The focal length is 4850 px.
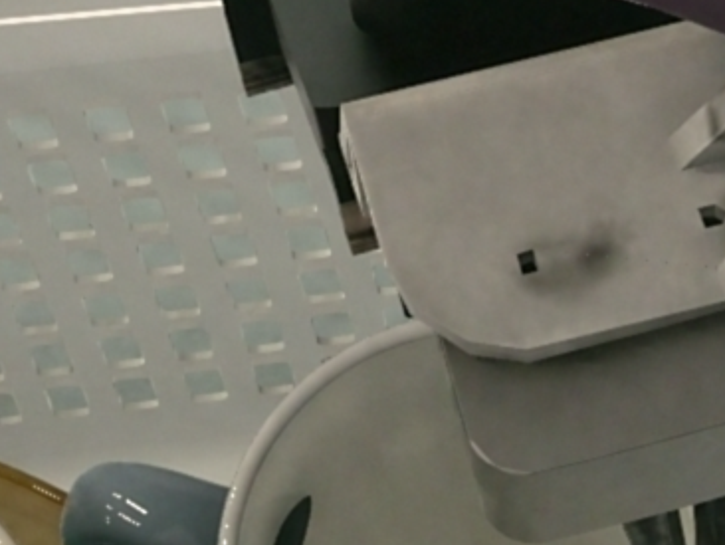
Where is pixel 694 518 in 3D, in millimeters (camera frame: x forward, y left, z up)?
(660, -45, -33)

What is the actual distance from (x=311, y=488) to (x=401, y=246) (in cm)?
19.4

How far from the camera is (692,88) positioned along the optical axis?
1.677 ft

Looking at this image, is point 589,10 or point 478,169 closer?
point 478,169

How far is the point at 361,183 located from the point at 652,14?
0.189 feet

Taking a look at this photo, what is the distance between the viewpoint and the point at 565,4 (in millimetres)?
570

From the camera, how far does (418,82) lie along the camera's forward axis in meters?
0.566

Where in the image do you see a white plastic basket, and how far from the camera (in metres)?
[82, 64], 0.687 metres

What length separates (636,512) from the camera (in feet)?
1.699

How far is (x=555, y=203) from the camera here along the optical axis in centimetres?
50.7

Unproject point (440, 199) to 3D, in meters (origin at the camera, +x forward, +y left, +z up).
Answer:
(0.507, -0.008, 0.008)

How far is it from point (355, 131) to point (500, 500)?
0.137 feet

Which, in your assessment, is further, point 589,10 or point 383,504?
point 383,504

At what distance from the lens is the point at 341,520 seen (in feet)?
2.325

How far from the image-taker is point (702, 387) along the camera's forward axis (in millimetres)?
502

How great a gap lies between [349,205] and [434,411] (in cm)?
14.5

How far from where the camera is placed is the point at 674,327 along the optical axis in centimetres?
50.5
